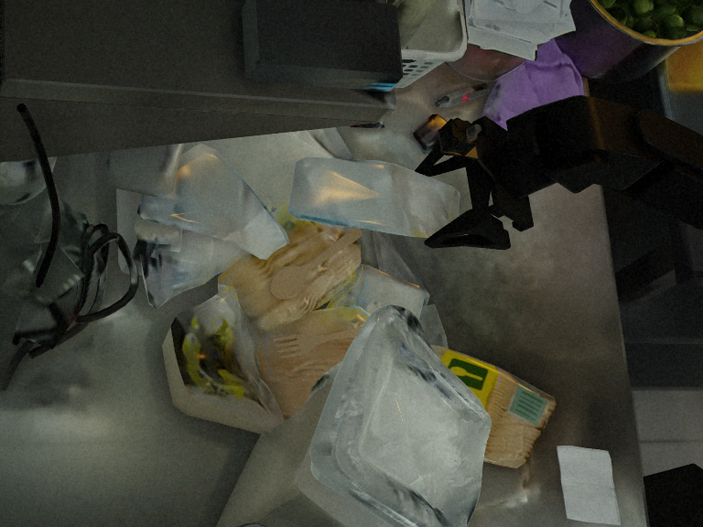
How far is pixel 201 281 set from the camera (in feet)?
4.715

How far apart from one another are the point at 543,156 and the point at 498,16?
21.8 cm

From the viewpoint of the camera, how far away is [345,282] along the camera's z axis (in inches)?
59.46

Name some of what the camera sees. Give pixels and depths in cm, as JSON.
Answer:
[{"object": "black box", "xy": [315, 28], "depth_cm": 112.7}, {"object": "cord", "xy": [52, 246], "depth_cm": 126.1}]

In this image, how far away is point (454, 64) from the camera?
1638 millimetres

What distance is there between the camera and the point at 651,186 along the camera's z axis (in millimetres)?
1416

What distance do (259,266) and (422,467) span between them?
1.122ft

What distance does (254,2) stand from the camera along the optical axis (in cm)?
111.8

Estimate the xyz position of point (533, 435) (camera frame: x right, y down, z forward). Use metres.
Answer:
(0.187, 0.176, 1.528)

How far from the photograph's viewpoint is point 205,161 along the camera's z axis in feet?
4.719

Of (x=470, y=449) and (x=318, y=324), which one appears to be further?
(x=318, y=324)

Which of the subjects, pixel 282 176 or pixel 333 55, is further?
pixel 282 176

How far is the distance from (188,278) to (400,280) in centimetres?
24.5

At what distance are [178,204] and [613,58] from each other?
54.9cm

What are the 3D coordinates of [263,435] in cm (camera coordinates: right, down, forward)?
(-8.5, 16.6, 143.7)

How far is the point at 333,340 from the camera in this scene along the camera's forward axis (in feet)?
4.872

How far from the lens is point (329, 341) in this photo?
4.866 feet

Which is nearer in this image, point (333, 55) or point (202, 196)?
point (333, 55)
